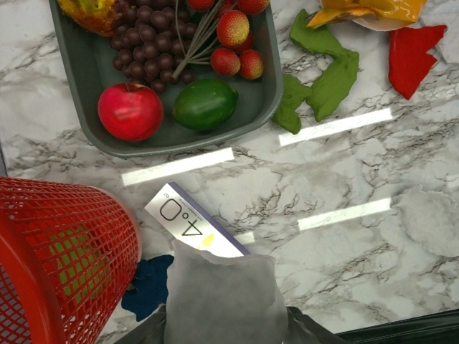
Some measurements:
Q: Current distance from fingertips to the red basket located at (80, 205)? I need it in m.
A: 0.210 m.
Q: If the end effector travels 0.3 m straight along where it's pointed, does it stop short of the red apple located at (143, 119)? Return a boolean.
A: False
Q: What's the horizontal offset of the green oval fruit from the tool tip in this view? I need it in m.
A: Left by 0.019 m.
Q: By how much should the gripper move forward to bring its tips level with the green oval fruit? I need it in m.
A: 0.222 m.
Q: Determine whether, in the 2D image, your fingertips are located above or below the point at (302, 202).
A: Below.
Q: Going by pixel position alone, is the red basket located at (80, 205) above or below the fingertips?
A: Above.
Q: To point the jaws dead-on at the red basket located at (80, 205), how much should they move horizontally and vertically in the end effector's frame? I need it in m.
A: Left by 0.153 m / down by 0.046 m.
